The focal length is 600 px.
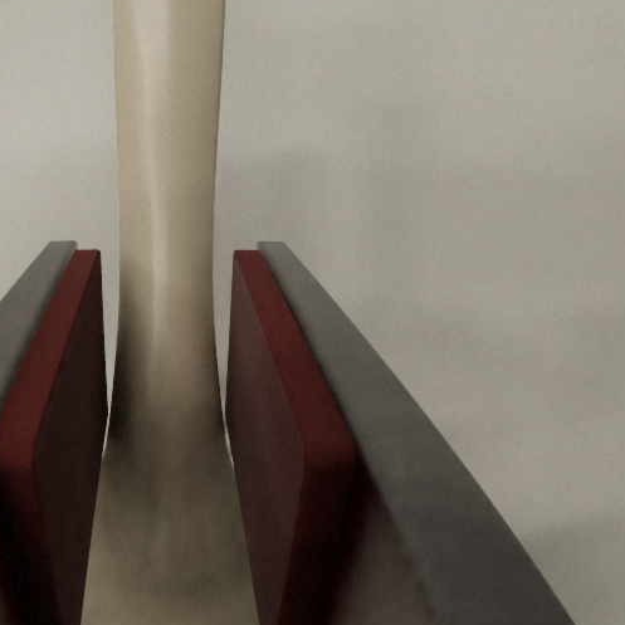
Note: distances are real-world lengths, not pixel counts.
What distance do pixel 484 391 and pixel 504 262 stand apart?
3.6 centimetres

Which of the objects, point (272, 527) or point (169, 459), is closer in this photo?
point (272, 527)

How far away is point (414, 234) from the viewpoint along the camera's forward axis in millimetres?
158

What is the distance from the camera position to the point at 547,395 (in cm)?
16.8

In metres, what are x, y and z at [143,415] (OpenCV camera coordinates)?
(-0.020, 0.012, 0.068)

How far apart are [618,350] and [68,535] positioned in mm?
176

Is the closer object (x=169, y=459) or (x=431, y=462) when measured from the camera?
(x=431, y=462)

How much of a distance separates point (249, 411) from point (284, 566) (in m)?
0.020

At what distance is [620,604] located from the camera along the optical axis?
0.180 metres

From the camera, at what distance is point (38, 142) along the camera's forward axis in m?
0.137

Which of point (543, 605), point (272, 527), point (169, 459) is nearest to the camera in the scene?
point (543, 605)

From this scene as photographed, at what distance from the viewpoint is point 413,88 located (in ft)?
0.515

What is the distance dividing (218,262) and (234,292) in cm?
8.0

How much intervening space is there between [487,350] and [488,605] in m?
0.146

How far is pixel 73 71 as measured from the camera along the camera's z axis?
0.139 meters

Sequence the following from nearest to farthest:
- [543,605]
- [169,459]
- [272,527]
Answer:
[543,605] → [272,527] → [169,459]

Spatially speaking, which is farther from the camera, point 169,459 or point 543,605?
point 169,459

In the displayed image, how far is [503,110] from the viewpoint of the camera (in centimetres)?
16.3

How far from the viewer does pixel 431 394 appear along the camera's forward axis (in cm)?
16.0

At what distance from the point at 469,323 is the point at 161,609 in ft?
0.388

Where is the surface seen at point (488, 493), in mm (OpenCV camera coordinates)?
(53, 51, 165)

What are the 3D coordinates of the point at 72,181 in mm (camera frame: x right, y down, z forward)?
(-59, -34, 140)

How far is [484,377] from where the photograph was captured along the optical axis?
0.163m
